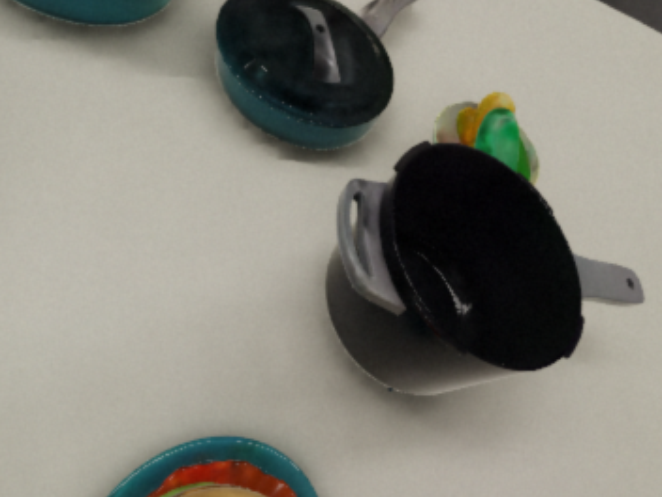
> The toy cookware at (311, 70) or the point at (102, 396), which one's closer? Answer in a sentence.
The nearer one is the point at (102, 396).
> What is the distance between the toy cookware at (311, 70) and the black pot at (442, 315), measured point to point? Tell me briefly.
Looks like 6.6 inches.
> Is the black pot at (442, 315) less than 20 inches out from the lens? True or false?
true
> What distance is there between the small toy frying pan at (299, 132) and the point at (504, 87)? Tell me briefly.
Close to 8.8 inches.
